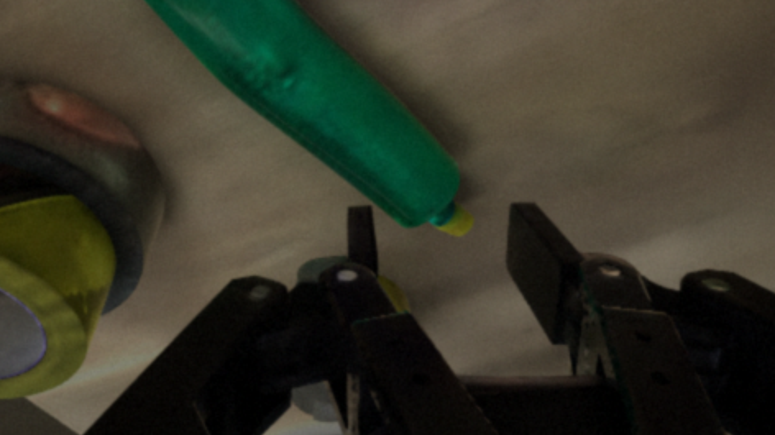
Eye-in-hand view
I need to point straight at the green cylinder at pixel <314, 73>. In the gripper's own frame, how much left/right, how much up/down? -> 4.0 centimetres to the left, 2.9 centimetres up
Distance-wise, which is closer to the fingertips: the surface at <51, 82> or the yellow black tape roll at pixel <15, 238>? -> the yellow black tape roll at pixel <15, 238>
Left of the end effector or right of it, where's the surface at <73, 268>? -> left
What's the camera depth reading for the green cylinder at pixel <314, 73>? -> ~25.5 centimetres
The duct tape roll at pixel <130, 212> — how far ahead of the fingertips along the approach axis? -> ~10.6 centimetres
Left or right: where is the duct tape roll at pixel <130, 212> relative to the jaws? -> left
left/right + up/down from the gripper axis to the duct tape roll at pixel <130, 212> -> 13.2 centimetres to the left, 4.3 centimetres down
